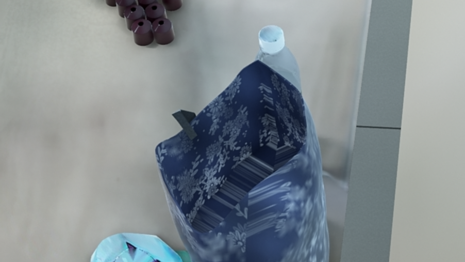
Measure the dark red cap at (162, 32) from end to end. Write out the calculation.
True span ≈ 3.9 cm
Endpoints: (159, 18), (166, 44)
Span in the image = √((166 − 159)² + (44 − 18)²) = 27 px
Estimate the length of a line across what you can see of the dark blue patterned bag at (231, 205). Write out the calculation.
True span ≈ 17.8 cm
Endpoints: (172, 219), (323, 185)
Span in the image = √((323 − 172)² + (219 − 185)²) = 155 px
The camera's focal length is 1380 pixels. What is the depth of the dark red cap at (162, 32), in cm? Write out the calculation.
Depth = focal length × true span / span in the image = 1380 × 3.9 / 27 = 199.3 cm
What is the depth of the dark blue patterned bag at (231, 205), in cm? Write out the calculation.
Depth = focal length × true span / span in the image = 1380 × 17.8 / 155 = 158.5 cm
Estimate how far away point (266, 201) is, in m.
1.501
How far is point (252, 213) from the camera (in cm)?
149.7
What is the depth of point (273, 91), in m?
1.624
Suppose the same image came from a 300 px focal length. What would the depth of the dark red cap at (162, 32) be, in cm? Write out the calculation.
Depth = focal length × true span / span in the image = 300 × 3.9 / 27 = 43.3 cm
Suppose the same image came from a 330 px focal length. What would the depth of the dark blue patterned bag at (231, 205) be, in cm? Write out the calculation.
Depth = focal length × true span / span in the image = 330 × 17.8 / 155 = 37.9 cm
